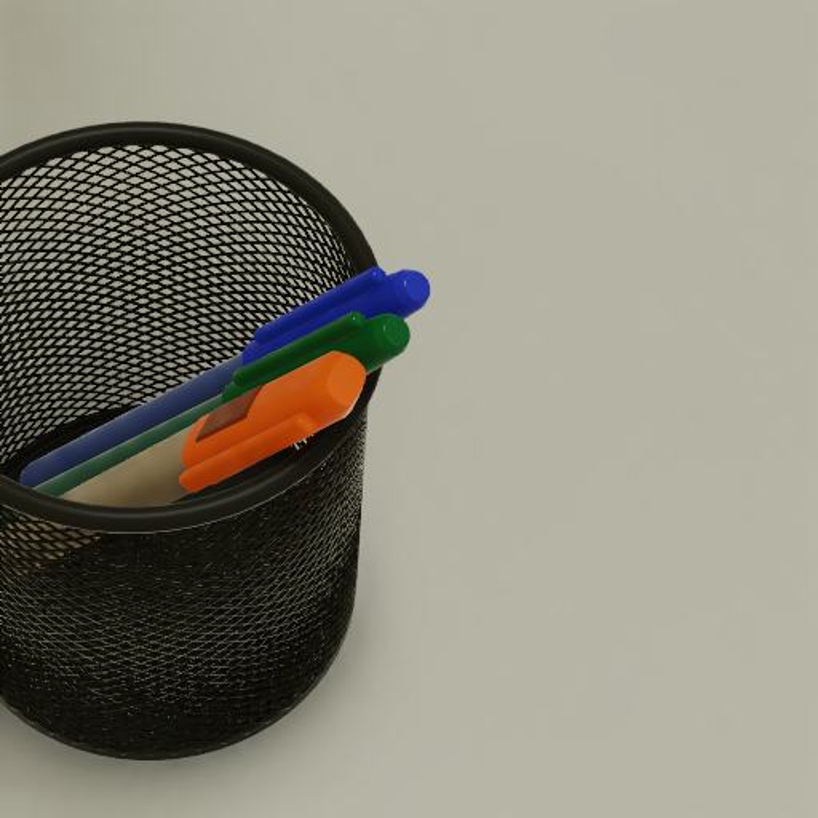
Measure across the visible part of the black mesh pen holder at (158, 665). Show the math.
Actual span ≈ 12.6 cm
Edges: (191, 124), (191, 756)
Apparent span = 756 - 124 = 632 px
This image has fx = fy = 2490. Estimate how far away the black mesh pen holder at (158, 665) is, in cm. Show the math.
Distance from the camera = focal length · actual span / apparent span = 2490 · 12.6 / 632 = 49.6 cm
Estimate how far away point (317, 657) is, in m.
0.503
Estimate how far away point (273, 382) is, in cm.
43.3
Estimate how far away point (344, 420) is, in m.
0.434
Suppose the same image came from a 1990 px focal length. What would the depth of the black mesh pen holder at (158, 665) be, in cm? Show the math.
Distance from the camera = focal length · actual span / apparent span = 1990 · 12.6 / 632 = 39.7 cm
